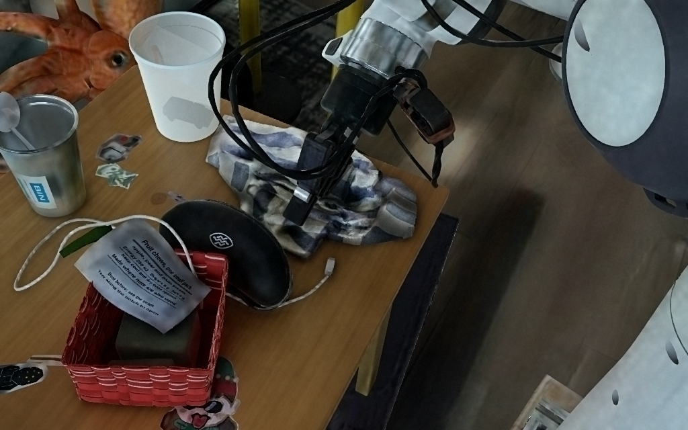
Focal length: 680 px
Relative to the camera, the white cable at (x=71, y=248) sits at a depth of 0.676 meters.
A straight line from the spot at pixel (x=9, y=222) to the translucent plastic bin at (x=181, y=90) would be 0.255 meters long.
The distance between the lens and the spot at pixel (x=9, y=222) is 0.805 meters.
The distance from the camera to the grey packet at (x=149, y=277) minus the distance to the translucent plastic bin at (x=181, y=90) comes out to -0.170 meters.
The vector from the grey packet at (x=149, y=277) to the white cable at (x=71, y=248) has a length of 0.085 meters.
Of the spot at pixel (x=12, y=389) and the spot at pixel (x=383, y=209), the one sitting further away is the spot at pixel (x=383, y=209).
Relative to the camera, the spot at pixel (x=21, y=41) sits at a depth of 1.783 meters.
